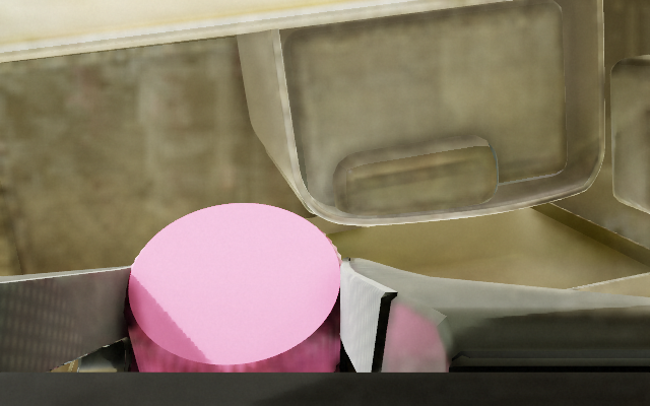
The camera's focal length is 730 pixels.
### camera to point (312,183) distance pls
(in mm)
366 millimeters

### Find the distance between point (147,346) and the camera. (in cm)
9.1 centimeters

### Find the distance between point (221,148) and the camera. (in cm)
56.7 centimeters

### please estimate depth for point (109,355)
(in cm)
10.0 centimeters

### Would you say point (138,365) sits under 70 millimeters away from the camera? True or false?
false

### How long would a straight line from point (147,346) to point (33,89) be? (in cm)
49.1 centimeters

